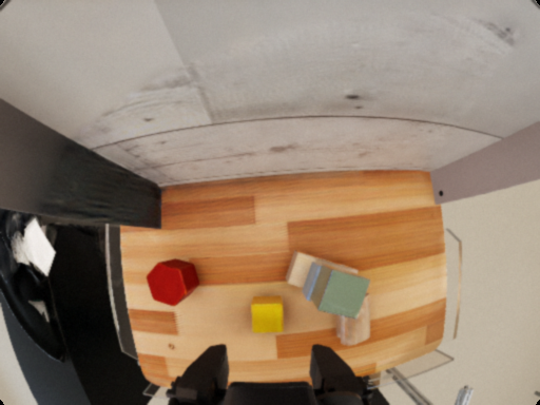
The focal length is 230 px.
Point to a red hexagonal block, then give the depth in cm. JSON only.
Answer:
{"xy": [180, 277], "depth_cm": 18.3}

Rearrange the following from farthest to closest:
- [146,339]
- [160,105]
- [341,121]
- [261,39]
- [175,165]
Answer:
[146,339], [175,165], [341,121], [160,105], [261,39]

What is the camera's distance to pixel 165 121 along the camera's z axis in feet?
0.350

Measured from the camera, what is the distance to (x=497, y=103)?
8.2 centimetres

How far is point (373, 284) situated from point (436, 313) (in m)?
0.112

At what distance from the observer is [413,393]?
12.69 inches

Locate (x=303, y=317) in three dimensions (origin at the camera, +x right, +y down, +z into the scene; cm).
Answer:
(3.5, 12.1, 21.8)

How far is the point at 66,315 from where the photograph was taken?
251 millimetres

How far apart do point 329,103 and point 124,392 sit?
613 millimetres

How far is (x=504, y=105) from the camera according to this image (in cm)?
8.1

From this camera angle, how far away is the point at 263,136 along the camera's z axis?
0.464 ft

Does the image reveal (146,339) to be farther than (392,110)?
Yes

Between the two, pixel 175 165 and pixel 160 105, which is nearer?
pixel 160 105

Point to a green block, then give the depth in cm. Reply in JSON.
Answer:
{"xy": [344, 284], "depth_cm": 13.8}

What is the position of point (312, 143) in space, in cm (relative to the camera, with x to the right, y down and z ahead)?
(3.1, -4.2, 16.0)

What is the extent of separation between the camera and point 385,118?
12.1 centimetres

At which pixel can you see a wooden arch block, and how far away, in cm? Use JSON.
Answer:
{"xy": [297, 273], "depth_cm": 19.7}

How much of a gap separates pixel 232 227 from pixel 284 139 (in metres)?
0.116

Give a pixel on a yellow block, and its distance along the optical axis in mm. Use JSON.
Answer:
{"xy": [266, 314], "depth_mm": 191}

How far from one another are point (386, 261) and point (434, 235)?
76 mm

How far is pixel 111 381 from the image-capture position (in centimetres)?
28.7
